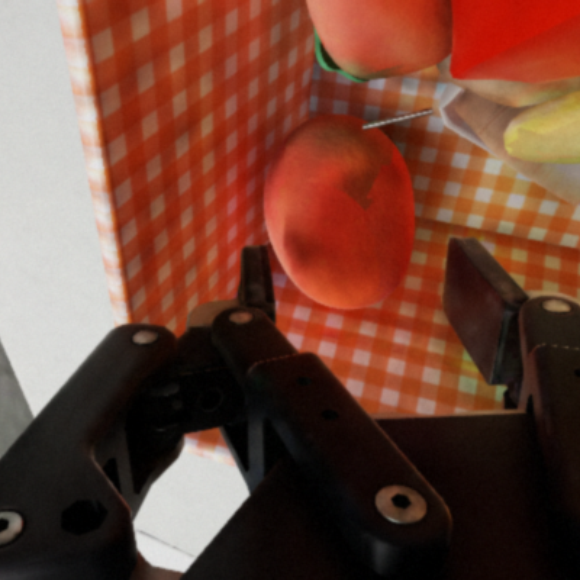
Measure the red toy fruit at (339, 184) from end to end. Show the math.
True span ≈ 5.4 cm
Edge pixels: (339, 114), (339, 308)
Apparent span = 308 - 114 = 194 px
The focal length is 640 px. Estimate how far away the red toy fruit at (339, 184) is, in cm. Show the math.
Depth = focal length · true span / apparent span = 640 · 5.4 / 194 = 17.8 cm
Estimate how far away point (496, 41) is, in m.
0.109
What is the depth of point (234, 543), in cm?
8.0
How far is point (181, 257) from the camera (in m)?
0.170
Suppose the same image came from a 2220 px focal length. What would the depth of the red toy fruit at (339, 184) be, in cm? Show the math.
Depth = focal length · true span / apparent span = 2220 · 5.4 / 194 = 61.8 cm
